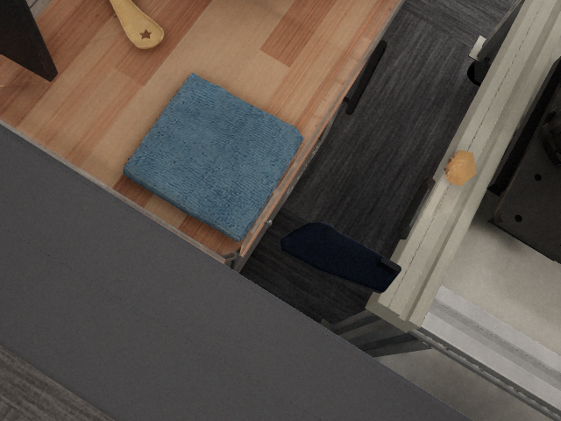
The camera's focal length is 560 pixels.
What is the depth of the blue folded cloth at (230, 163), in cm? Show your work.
Physical size ≈ 11.0 cm
Endpoints: (156, 118), (273, 190)
Size in the image = sqrt((273 - 156)^2 + (190 - 118)^2) = 137 px
Distance from the camera = focal length * physical size / size in the image = 560 * 11.0 / 137 = 45.0 cm
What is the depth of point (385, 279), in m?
0.432
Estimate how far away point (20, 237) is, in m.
0.193
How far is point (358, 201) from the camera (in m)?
1.014
